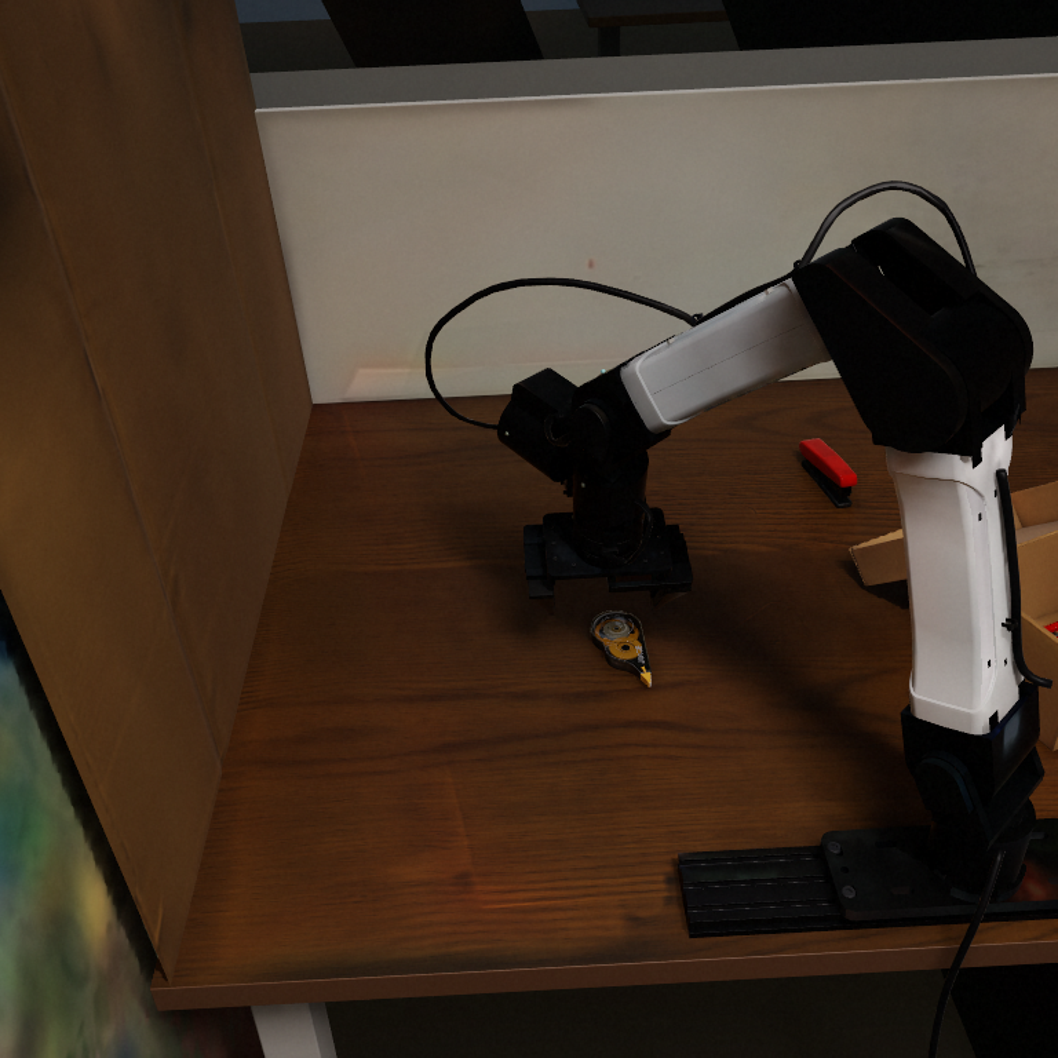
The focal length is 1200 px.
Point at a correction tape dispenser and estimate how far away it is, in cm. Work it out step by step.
Location: (631, 649)
Endpoints: (603, 654), (646, 645)
Size in pixels = √((646 − 603)² + (654 − 645)²) = 44 px
True size ≈ 3.9 cm
Depth = focal length × true size ÷ size in pixels = 1200 × 3.9 ÷ 44 = 106.4 cm
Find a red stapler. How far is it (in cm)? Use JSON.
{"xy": [836, 474], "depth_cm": 124.2}
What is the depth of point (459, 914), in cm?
85.8
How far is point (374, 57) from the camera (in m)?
1.296
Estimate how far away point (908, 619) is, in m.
1.109
